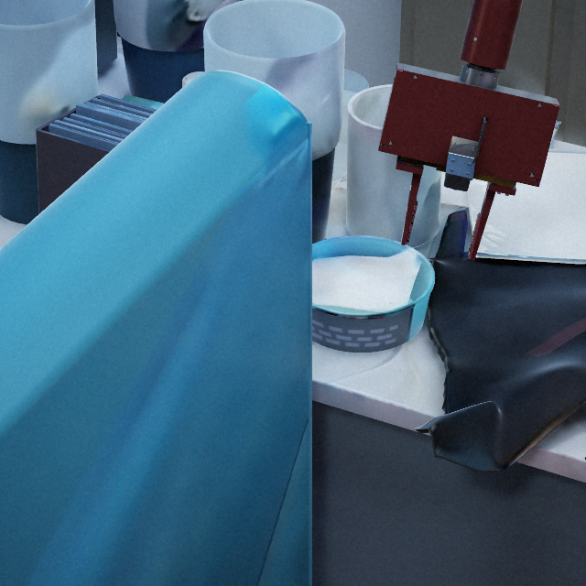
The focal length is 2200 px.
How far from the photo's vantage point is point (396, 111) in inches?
83.88

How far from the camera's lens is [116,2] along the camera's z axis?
99.38 inches

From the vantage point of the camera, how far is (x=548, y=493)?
2114 millimetres

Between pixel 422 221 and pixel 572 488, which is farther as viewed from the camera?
pixel 422 221

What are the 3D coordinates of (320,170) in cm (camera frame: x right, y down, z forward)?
(2.8, -12.6, 226.6)

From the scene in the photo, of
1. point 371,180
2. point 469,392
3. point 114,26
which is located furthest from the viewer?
point 114,26

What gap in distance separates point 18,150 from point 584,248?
605mm

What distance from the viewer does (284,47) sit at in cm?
230.3

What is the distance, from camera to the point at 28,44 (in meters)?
2.234

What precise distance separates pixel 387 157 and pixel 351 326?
0.708ft

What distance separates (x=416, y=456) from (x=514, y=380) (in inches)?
6.01

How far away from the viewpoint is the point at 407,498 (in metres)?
2.202

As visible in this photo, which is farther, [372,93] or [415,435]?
[372,93]

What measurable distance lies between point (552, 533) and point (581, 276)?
291 millimetres

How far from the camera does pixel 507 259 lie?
230.9cm

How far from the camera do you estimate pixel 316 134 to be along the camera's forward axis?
2.227 m

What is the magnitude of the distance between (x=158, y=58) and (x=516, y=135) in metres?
0.557

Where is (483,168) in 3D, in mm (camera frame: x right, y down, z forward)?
(186, -121, 2140)

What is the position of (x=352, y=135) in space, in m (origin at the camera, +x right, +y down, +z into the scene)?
(0.062, -0.163, 2.284)

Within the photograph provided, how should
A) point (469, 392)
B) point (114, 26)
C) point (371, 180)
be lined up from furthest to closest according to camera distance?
point (114, 26) > point (371, 180) > point (469, 392)

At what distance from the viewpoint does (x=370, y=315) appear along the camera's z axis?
6.992 ft

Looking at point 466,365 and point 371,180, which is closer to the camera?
point 466,365

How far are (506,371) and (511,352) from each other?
41 mm
